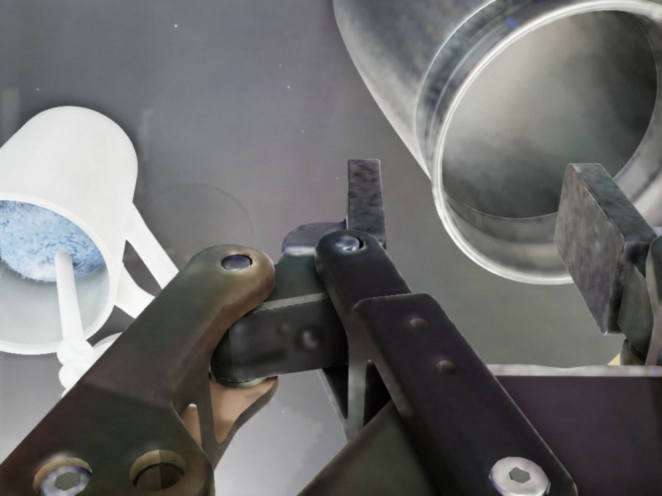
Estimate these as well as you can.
[request] How far away does point <0, 24> sit from the point where this was shot?
(a) 83 centimeters
(b) 39 centimeters
[reply] b
[request] Farther one, point <384, 190> or the white mug at <97, 196>?
(a) point <384, 190>
(b) the white mug at <97, 196>
[reply] a
[request] How far off is point <231, 139> from whoever took this picture?
(a) 25 centimeters
(b) 74 centimeters
(c) 43 centimeters
[reply] c
[request] Check whether point <191, 366> lies at a greater depth than point <507, 346>.
(a) Yes
(b) No
[reply] b
[request] Point <321, 288> or point <147, 427>, farther from camera?
(a) point <147, 427>
(b) point <321, 288>
[reply] b
[request] how far between point <191, 366> and the white mug at <97, 196>
(a) 126 centimeters
(b) 57 centimeters
(c) 26 centimeters
[reply] c
[request] How far off is point <384, 190> from point <231, 139>?
(a) 5 centimeters
(b) 2 centimeters
(c) 10 centimeters
(d) 21 centimeters
[reply] c
